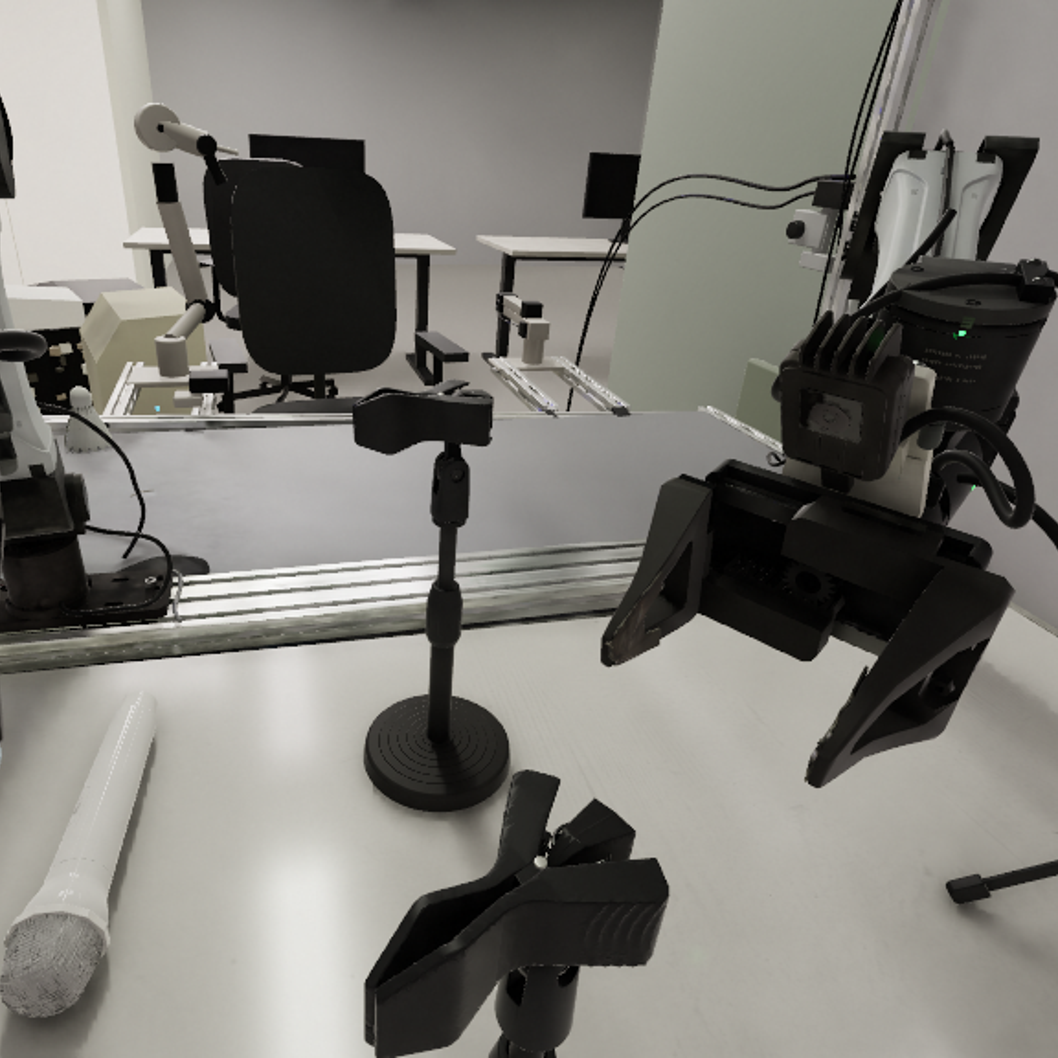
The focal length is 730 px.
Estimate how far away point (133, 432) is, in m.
1.114
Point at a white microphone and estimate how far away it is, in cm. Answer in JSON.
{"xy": [32, 961], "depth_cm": 36.0}
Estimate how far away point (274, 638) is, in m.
0.683
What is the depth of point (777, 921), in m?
0.448
